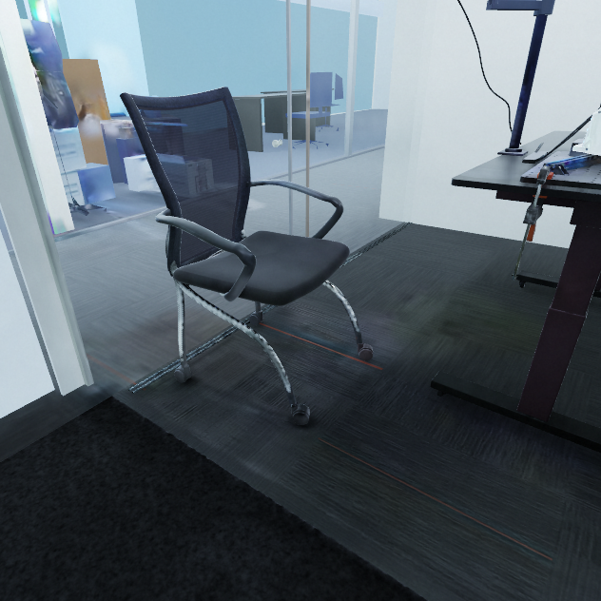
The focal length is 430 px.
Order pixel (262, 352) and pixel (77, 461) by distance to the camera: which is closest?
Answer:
pixel (77, 461)
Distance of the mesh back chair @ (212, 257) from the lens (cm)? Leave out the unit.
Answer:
146.3
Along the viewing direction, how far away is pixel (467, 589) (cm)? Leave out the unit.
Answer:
89.1
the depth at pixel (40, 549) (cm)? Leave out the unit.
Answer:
93.9
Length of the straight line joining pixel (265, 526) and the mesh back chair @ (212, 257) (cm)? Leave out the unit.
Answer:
84.7
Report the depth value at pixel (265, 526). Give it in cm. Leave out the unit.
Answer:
100.8
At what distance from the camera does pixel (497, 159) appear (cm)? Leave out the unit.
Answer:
134.5
